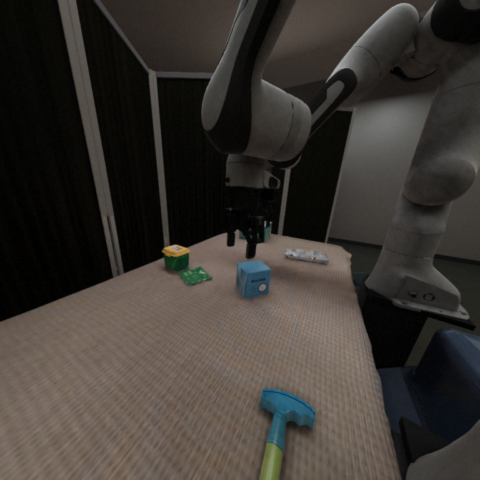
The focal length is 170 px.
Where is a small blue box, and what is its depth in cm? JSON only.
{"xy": [255, 278], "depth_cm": 46.2}
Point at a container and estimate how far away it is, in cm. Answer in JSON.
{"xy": [179, 256], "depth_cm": 58.3}
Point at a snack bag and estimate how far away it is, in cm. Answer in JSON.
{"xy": [312, 254], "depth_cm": 75.0}
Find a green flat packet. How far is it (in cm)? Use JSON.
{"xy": [192, 274], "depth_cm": 56.9}
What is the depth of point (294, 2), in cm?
15.7
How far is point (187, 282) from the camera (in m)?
0.525
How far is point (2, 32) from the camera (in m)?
0.499
